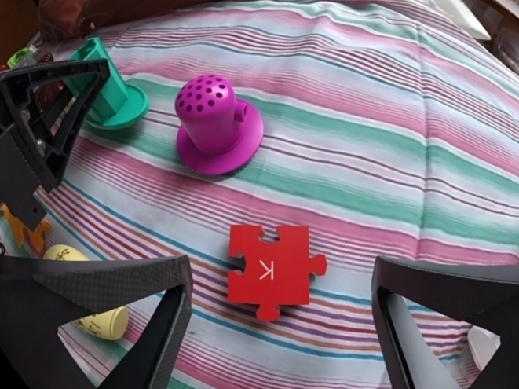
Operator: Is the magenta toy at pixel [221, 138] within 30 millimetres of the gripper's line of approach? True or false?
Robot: false
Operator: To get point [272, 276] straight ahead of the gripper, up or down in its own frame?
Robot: down
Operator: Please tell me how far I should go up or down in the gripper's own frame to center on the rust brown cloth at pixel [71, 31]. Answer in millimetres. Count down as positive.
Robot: -231
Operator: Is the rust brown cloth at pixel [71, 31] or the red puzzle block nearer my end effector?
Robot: red puzzle block
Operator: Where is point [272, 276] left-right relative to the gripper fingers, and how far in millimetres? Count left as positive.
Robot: 4
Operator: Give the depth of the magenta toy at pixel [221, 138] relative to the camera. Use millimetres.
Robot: 118
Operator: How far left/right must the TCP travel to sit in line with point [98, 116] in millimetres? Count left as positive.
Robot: 133
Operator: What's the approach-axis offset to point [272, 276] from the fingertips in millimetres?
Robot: 17
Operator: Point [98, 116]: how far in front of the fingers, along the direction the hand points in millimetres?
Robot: 60
